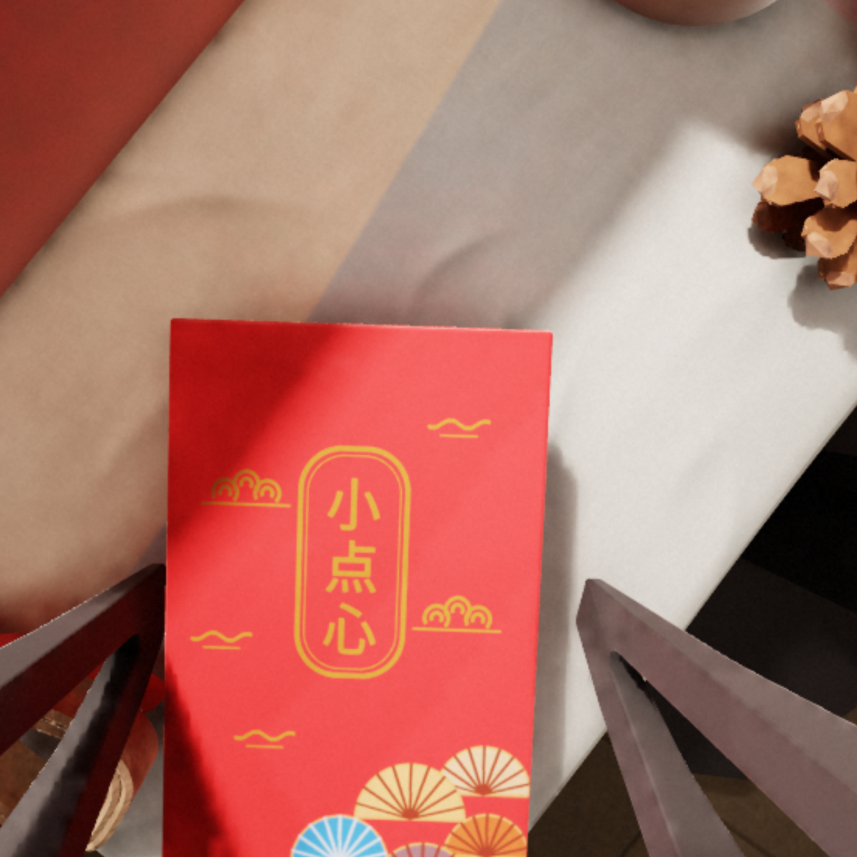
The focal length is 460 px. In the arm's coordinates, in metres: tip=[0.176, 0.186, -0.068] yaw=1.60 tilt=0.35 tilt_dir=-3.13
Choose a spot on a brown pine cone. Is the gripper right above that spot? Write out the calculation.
Brown pine cone: at (842, 182)
Spot straight below the gripper: (373, 550)
Gap right in the image ≈ 0.107 m
Gap up in the image ≈ 0.099 m
Image right, in the arm's axes = (cos(yaw), sin(yaw)) = (cos(1.60), sin(1.60)) = (-0.029, 1.000)
Image up, in the arm's axes = (-sin(yaw), cos(yaw)) = (-1.000, -0.029)
Move = gap right × image right + gap up × image up = 0.107 × (-0.029, 1.000) + 0.099 × (-1.000, -0.029) = (-0.102, 0.104) m
Goal = tip + move = (0.176, 0.186) + (-0.102, 0.104) = (0.074, 0.290) m
Length of the move = √((-0.102)² + 0.104²) = 0.146 m
Lined up (within 0.02 m)? 0.146 ≥ 0.02, so no
